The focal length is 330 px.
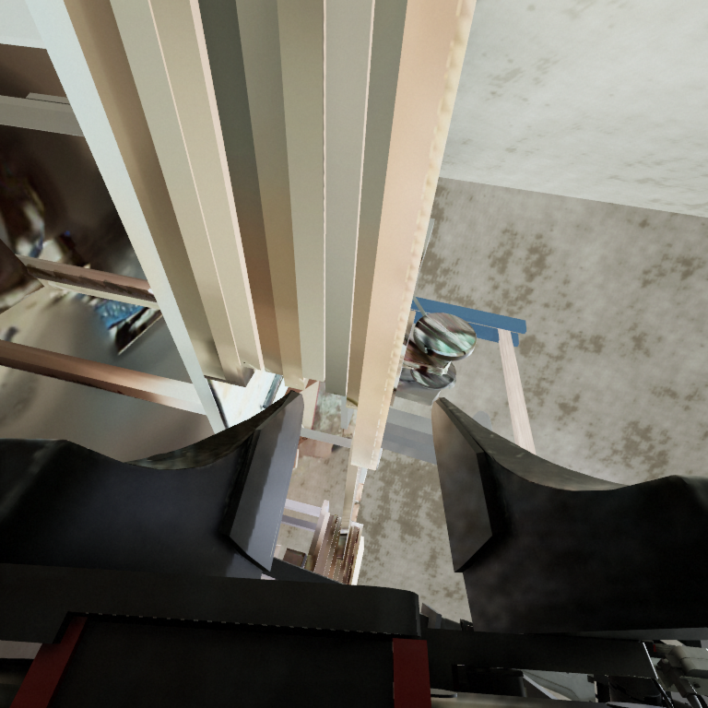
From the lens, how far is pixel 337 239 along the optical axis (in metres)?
0.153

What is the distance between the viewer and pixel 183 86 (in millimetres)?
123

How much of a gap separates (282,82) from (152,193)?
0.281 ft

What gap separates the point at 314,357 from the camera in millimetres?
205

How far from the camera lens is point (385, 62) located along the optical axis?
11.0 cm

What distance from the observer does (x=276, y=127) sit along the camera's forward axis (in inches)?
5.01

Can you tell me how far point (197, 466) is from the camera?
0.220 ft

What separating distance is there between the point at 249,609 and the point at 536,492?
56 millimetres

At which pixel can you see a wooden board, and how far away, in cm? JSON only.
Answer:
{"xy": [413, 175], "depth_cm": 9.2}

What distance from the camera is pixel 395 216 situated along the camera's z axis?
0.100 m

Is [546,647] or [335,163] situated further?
[335,163]

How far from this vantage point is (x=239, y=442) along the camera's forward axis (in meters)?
0.090

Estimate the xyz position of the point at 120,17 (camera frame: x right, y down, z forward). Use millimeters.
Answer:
(-81, -116, 113)

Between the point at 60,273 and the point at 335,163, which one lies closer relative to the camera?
the point at 335,163

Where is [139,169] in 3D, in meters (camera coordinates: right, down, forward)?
(-0.100, -0.086, 0.153)

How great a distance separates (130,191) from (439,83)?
158 millimetres

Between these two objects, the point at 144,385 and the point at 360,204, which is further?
the point at 144,385

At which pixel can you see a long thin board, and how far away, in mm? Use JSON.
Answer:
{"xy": [348, 47], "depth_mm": 108}

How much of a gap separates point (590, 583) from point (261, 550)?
88 millimetres
